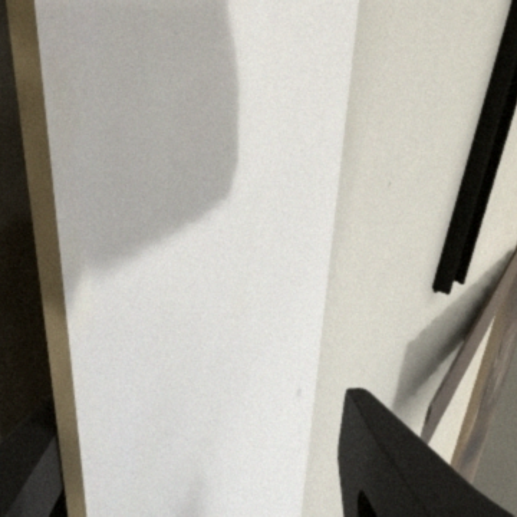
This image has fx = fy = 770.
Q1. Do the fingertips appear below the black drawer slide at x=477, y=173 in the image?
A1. yes

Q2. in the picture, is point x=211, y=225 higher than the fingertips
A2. yes

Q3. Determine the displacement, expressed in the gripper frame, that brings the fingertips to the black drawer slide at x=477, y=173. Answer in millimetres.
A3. 114 right / 55 down / 208 forward

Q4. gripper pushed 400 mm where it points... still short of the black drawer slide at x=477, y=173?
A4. no

